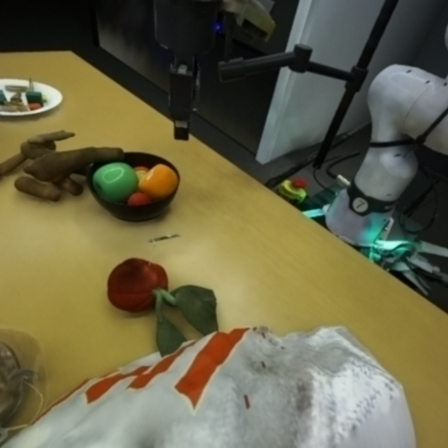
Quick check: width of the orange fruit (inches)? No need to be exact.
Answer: 3 in
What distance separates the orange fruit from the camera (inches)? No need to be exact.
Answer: 21 in
